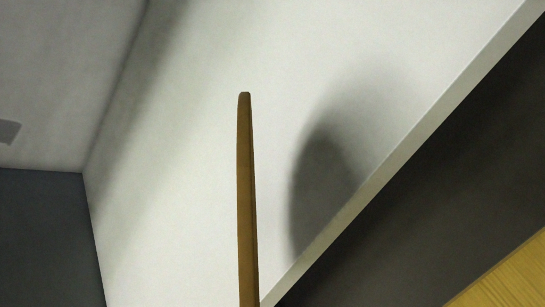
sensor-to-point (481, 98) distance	32.6 cm
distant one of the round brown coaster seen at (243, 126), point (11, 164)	point (11, 164)
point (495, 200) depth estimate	31.0 cm
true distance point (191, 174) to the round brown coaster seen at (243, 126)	18.8 cm
